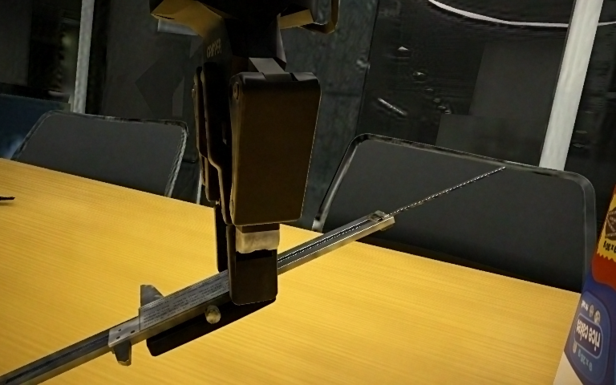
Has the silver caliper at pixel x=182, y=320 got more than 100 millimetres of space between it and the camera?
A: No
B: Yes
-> B
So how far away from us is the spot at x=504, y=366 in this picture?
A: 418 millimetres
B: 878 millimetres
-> A
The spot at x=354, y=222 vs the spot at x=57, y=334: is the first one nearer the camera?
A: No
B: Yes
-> B
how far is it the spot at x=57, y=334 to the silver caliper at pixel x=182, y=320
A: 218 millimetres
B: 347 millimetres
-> A
